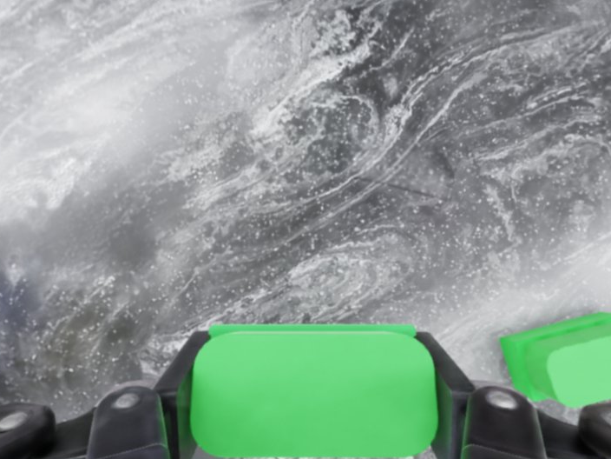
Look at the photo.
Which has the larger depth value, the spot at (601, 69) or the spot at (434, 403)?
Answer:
spot at (601, 69)
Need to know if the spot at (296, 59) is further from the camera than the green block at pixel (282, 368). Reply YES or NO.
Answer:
YES
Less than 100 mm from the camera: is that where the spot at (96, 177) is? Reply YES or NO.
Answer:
NO
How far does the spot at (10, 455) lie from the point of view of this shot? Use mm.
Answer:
61
